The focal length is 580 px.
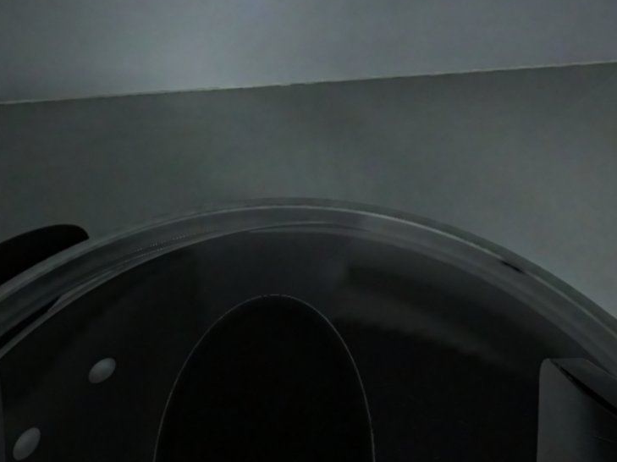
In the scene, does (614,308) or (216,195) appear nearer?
(614,308)

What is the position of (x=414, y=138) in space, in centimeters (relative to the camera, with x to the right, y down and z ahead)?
(7.7, -6.7, 42.2)

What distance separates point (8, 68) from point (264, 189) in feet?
0.805

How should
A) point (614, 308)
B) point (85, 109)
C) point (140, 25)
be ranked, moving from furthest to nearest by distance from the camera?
point (85, 109) → point (140, 25) → point (614, 308)

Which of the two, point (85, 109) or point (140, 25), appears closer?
point (140, 25)

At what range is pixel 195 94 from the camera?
0.481m

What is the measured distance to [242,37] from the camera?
454mm

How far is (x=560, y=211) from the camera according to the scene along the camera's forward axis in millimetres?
362

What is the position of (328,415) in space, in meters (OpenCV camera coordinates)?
(0.003, 0.031, 0.096)

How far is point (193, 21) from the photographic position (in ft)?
1.454

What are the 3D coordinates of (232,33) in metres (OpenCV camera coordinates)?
(-0.059, -0.154, 0.451)

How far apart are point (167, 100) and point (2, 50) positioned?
0.428 feet

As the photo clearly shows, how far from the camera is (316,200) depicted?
0.207m

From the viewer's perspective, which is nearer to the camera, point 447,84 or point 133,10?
point 133,10

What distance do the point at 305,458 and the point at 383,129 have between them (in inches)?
14.29

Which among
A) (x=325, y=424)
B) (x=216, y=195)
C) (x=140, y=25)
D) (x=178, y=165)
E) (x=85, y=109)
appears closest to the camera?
(x=325, y=424)

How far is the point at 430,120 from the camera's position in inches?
17.20

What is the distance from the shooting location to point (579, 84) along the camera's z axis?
0.461 meters

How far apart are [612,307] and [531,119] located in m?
0.174

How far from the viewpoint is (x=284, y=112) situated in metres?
0.454

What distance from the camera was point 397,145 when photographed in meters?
0.417

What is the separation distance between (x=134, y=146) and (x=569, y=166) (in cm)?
30.9

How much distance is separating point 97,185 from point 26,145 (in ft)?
0.279
